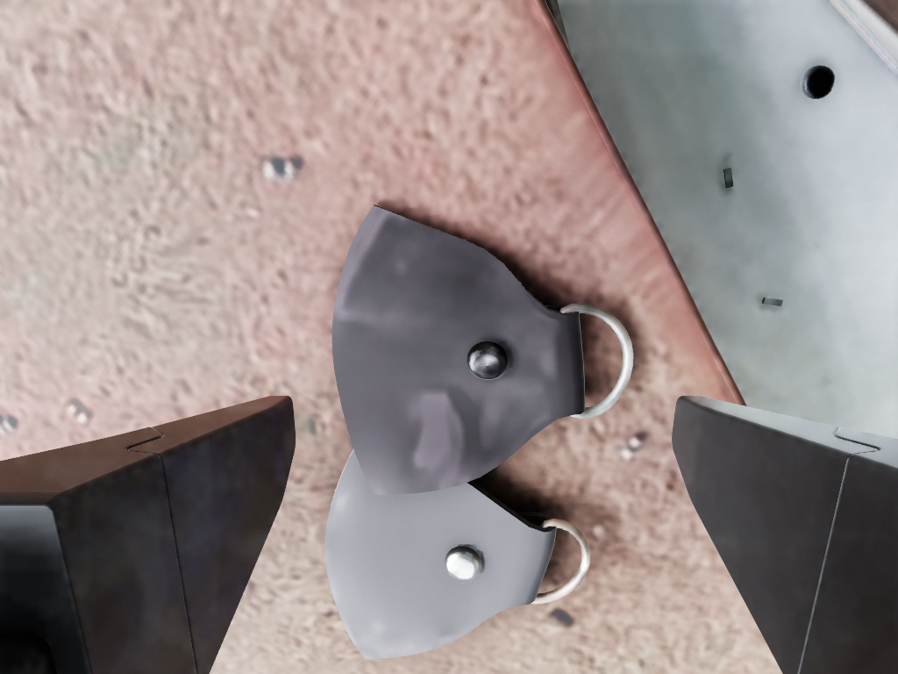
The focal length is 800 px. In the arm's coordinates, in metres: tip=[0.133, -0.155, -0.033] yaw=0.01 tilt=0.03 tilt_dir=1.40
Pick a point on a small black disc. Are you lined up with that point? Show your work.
Small black disc: pixel (812, 88)
Where the gripper would land: (480, 373)
Error right in the picture: about 0.089 m
Error up in the picture: about 0.052 m
Picture right, in the arm's axes = (cos(yaw), sin(yaw)) = (cos(0.01), sin(0.01)) = (1.000, 0.010)
Picture up, in the arm's axes = (-sin(yaw), cos(yaw)) = (-0.010, 1.000)
Move = error right * picture right + error up * picture up = 0.089 * (1.000, 0.010) + 0.052 * (-0.010, 1.000) = (0.088, 0.053) m
Target = tip + move = (0.133, -0.155) + (0.088, 0.053) = (0.221, -0.102) m
Length of the move = sqrt(0.088^2 + 0.053^2) = 0.103 m
Lined up (within 0.02 m)? 0.103 >= 0.02, so no
